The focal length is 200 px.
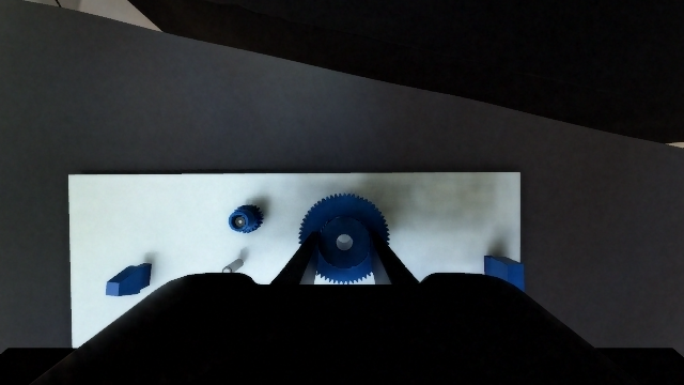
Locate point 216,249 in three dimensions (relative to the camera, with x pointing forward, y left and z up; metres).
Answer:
(0.172, 0.107, -0.049)

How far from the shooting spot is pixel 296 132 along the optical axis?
0.178 meters

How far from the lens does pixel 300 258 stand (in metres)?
0.104

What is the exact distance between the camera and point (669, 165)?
0.592ft

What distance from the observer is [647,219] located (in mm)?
181

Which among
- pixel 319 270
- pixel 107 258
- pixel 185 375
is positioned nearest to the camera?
pixel 185 375

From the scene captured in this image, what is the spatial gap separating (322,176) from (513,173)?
16.4 cm

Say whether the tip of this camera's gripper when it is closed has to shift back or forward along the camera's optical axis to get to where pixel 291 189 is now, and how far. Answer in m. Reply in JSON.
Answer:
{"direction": "forward", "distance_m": 0.039}

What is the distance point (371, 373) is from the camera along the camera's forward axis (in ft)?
0.047

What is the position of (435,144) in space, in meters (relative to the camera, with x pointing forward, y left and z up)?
(0.179, -0.083, 0.042)

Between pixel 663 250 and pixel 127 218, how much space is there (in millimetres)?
471

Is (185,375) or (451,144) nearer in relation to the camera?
(185,375)

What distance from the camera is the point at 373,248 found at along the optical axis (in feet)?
0.380

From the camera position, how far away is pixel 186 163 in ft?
0.582

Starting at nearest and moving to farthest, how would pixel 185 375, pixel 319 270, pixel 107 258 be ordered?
1. pixel 185 375
2. pixel 319 270
3. pixel 107 258

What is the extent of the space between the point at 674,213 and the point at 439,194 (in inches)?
8.51

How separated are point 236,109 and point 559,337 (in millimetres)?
212

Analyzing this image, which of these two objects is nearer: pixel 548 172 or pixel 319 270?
pixel 319 270

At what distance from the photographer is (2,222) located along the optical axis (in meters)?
0.177

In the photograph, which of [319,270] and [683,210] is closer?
[319,270]

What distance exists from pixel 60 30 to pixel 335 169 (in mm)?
267

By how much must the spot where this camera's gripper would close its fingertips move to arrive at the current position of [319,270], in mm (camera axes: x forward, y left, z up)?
(5, 15, -24)

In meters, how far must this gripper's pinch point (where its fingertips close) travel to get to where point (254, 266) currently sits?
0.090

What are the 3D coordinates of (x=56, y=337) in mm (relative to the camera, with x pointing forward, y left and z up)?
(178, 253, -128)

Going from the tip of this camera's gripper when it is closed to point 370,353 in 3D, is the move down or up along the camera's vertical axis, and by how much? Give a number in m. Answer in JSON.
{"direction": "up", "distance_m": 0.017}

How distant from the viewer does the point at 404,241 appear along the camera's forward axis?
0.567 feet

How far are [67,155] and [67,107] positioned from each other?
0.042 m
